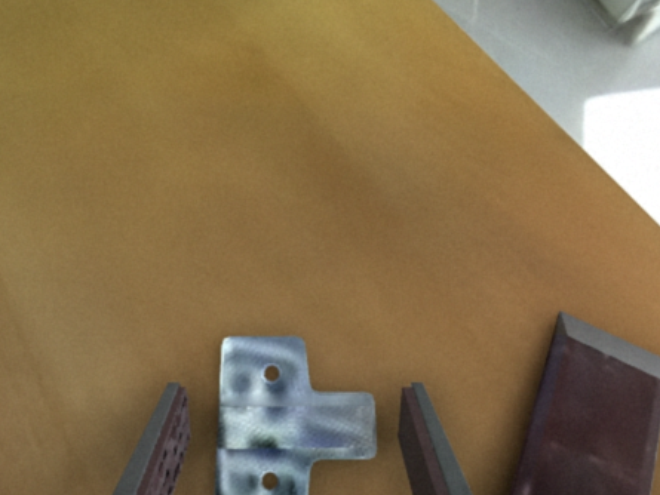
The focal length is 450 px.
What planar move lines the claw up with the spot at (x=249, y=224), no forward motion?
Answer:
Jog 18 millimetres left and 45 millimetres up.
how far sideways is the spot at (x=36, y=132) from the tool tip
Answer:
103 millimetres left.
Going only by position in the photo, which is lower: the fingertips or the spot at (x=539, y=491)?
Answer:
In the photo, the spot at (x=539, y=491) appears lower than the fingertips.
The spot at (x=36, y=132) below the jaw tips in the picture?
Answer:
No.
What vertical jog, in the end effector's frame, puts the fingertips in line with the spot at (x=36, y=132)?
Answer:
It's 76 millimetres up.
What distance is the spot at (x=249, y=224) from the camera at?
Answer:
It's roughly 169 millimetres from the lens.
